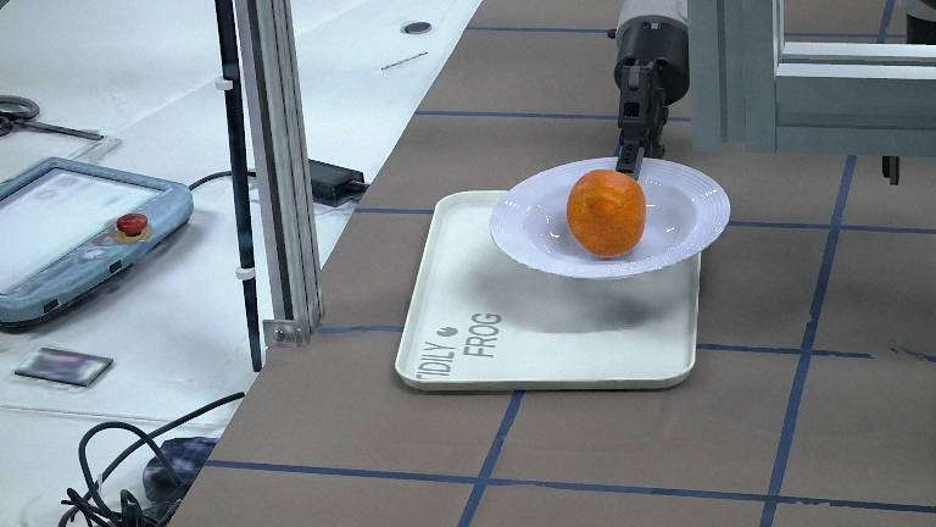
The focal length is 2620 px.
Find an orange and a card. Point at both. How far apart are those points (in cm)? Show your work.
Orange: at (599, 203), depth ≈ 235.7 cm
Card: at (45, 362), depth ≈ 256.3 cm
Offset across the image ≈ 55.2 cm
Depth offset = 256.3 − 235.7 = 20.6 cm
Total distance = √(offset across the image² + depth offset²) = √(55.2² + 20.6²) = 58.9 cm
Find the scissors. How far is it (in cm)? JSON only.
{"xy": [20, 116], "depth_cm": 310.1}
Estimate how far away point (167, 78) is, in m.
3.189
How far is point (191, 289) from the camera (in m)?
2.688
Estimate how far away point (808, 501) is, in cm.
210.3
